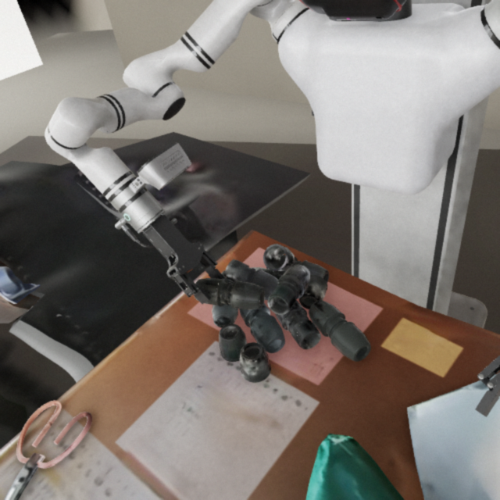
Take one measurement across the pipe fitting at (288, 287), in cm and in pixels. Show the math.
True size ≈ 4.6 cm
Edges: (278, 279), (299, 297)
Apparent size = sqrt((299 - 278)^2 + (297 - 279)^2) = 28 px
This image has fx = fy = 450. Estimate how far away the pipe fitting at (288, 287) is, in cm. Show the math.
Depth = focal length * true size / apparent size = 450 * 4.6 / 28 = 73.9 cm
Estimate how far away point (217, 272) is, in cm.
75.7
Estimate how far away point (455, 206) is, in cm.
92.5
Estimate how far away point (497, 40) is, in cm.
56.4
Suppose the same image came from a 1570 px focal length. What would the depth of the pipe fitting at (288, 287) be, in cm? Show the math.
Depth = focal length * true size / apparent size = 1570 * 4.6 / 28 = 257.9 cm
